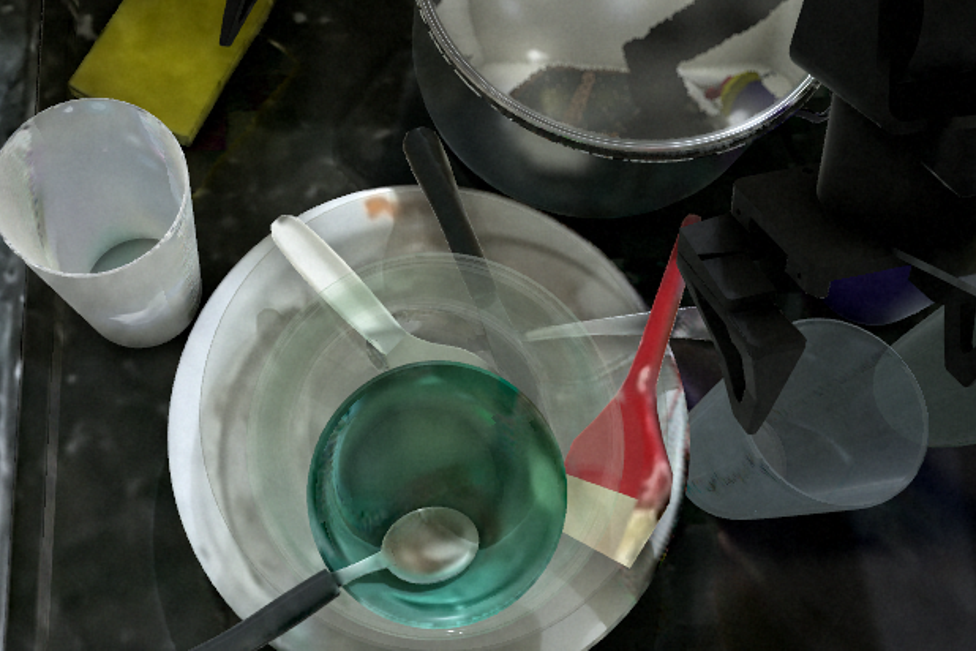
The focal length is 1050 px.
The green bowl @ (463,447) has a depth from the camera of 0.52 meters.
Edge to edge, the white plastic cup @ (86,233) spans 0.08 meters.
